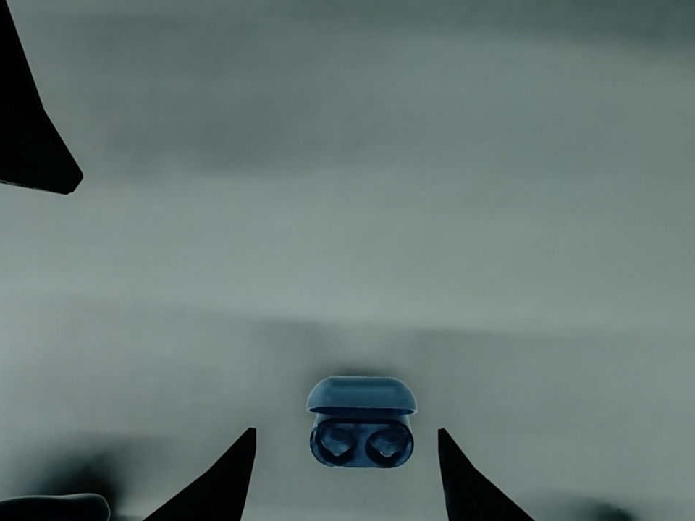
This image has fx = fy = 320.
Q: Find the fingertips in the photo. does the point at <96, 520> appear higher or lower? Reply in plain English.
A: In the photo, the point at <96, 520> appears lower than the fingertips.
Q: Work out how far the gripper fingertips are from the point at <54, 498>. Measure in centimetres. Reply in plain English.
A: The distance separating the point at <54, 498> from the fingertips is 14.2 centimetres.
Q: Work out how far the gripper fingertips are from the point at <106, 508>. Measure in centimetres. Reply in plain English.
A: The distance separating the point at <106, 508> from the fingertips is 14.1 centimetres.
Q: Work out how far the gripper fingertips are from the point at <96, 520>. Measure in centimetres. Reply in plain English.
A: The distance separating the point at <96, 520> from the fingertips is 13.8 centimetres.
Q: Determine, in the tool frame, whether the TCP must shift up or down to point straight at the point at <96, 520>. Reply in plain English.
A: In the gripper frame, the vertical direction toward the point at <96, 520> is down.
